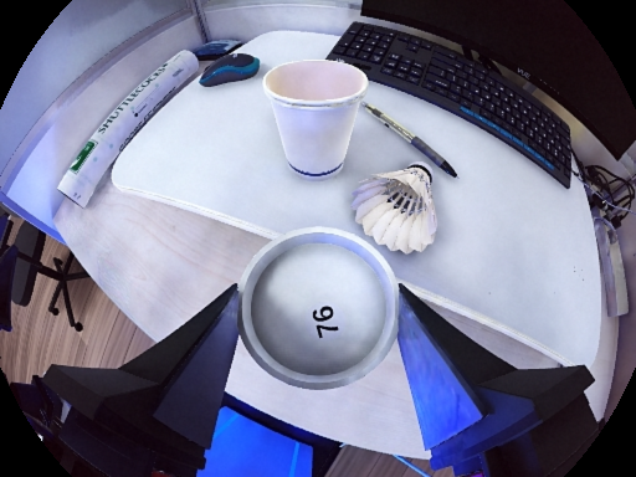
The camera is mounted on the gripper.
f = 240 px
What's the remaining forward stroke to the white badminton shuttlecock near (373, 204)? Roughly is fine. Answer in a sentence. The white badminton shuttlecock near (373, 204) is 0.10 m ahead.
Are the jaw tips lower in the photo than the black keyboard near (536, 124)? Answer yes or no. Yes.
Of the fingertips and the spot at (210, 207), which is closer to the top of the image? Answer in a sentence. The spot at (210, 207) is nearer the top of the image than the fingertips.
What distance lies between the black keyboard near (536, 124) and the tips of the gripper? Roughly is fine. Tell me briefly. Roughly 0.41 m.
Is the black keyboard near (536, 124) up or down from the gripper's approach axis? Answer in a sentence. In the gripper's own frame, the vertical direction toward the black keyboard near (536, 124) is up.
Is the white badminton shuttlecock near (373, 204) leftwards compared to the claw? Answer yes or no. No
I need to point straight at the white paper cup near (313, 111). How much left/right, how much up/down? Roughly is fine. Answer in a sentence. It needs 0.00 m to the left and 0.07 m up.
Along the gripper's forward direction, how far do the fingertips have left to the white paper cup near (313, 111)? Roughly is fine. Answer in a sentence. It's 0.07 m.
